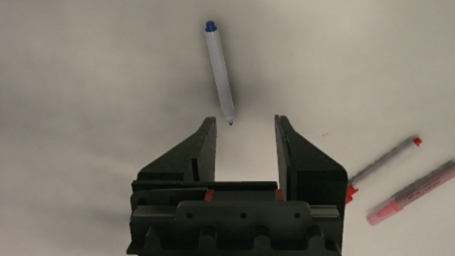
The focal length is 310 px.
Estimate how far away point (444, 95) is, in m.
0.253
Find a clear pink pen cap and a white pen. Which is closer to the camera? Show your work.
Clear pink pen cap: at (371, 217), depth: about 34.1 cm
White pen: at (221, 89), depth: about 23.2 cm
Comparison: 23.2 < 34.1
Answer: white pen
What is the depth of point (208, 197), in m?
0.123
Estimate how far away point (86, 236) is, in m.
0.365
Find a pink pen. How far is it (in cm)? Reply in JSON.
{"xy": [422, 188], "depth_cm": 31.2}
